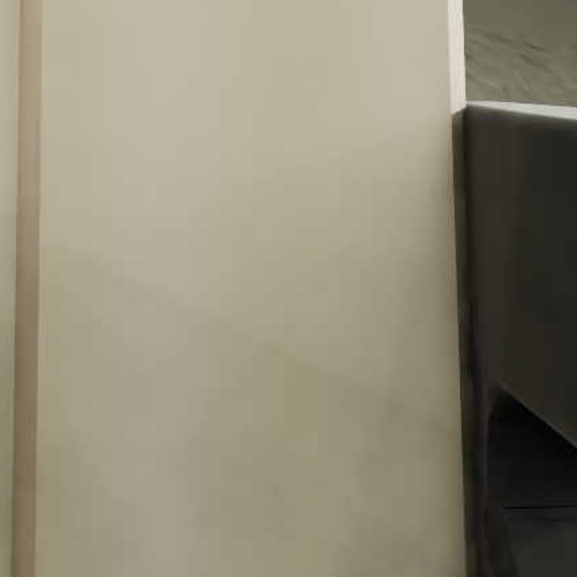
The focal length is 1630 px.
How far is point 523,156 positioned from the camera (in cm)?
5.3

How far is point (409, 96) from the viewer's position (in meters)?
0.064

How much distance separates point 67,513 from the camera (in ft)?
0.203

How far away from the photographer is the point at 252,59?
6.4cm

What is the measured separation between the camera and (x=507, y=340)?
5.7 centimetres

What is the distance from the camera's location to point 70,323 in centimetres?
6.3

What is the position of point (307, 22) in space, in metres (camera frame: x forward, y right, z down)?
(0.064, 0.001, -0.011)

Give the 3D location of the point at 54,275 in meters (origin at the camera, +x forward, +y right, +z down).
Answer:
(0.063, -0.009, -0.001)

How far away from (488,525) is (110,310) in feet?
0.053

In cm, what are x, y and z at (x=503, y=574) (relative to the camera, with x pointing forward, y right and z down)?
(6.0, 0.8, 1.0)

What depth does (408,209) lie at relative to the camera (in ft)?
0.209

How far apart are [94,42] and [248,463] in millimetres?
17

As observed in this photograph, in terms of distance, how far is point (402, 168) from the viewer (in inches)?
2.51

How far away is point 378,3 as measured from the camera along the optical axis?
64 millimetres
